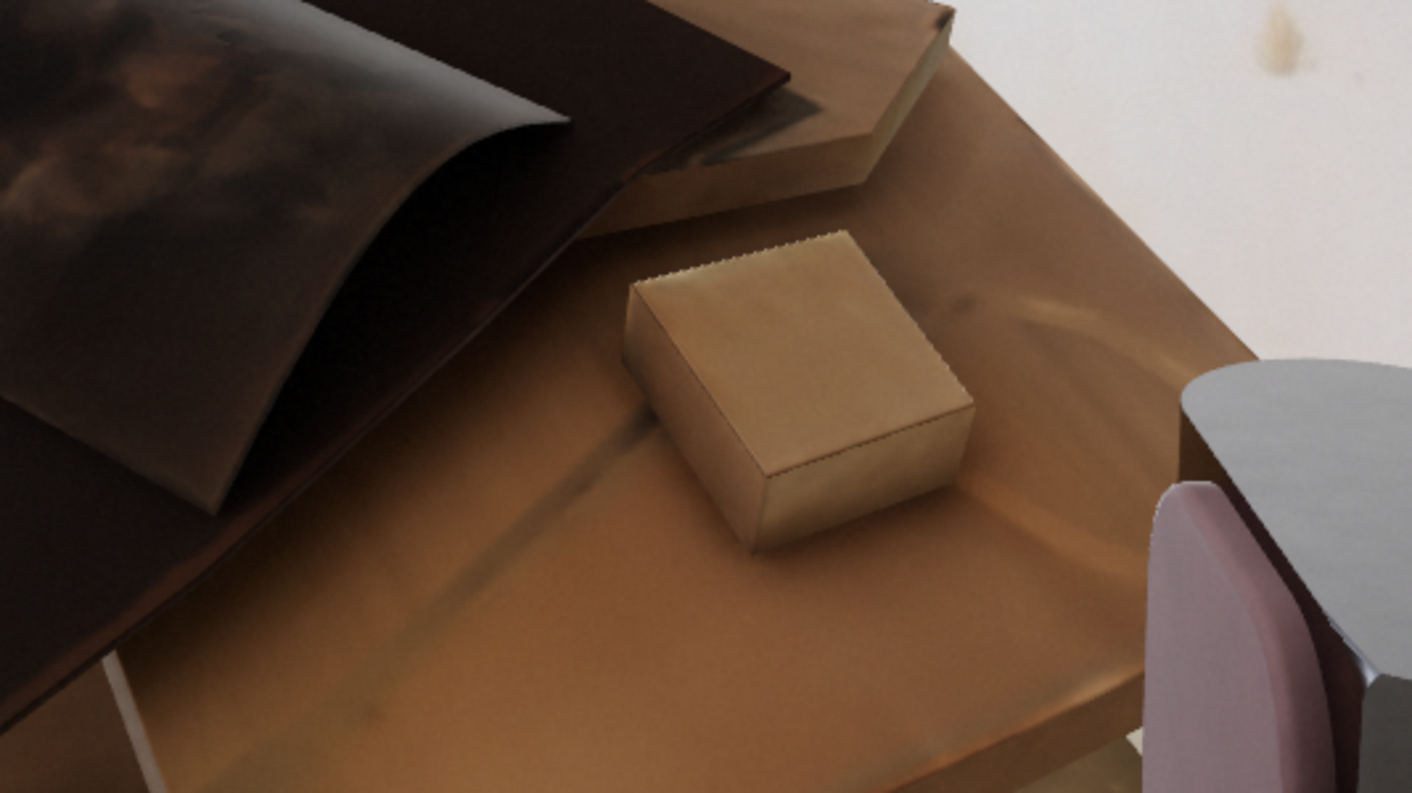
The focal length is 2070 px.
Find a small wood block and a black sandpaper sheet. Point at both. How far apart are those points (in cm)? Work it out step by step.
Small wood block: pixel (794, 337), depth: about 36.1 cm
Black sandpaper sheet: pixel (101, 104), depth: about 35.1 cm
Offset across the image: about 12.6 cm
Depth offset = 36.1 - 35.1 = 1.0 cm
Distance = sqrt(offset across the image^2 + depth offset^2) = sqrt(12.6^2 + 1.0^2) = 12.6 cm
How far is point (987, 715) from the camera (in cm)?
32.8
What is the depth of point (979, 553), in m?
0.35
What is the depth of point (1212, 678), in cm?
11.8
